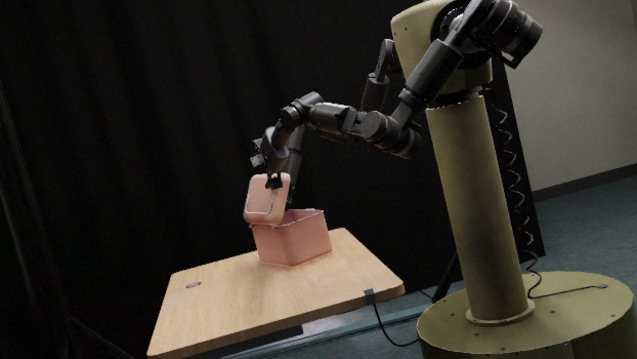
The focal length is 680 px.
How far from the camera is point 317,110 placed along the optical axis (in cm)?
158.0

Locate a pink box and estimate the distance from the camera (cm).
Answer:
[290,241], 193.6 cm

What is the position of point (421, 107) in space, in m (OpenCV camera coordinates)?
(0.220, -0.154, 1.454)

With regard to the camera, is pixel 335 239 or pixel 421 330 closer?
pixel 421 330

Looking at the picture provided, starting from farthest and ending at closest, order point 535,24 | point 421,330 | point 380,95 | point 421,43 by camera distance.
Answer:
point 380,95 > point 421,330 > point 421,43 > point 535,24

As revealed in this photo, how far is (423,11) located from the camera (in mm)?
1655

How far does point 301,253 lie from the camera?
195.3cm

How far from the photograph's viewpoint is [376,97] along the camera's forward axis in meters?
2.254

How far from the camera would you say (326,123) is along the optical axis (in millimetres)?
1553

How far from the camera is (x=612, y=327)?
1675mm

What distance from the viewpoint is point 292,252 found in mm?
1940

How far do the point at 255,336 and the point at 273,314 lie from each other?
0.247ft

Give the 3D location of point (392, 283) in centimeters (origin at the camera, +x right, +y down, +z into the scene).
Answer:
(17.2, 24.1, 157.6)

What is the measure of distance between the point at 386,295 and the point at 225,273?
69.5 cm

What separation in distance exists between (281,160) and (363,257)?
1.164 ft

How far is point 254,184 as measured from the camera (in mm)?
2063

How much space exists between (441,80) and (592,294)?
845 mm

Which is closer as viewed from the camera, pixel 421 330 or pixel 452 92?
pixel 452 92
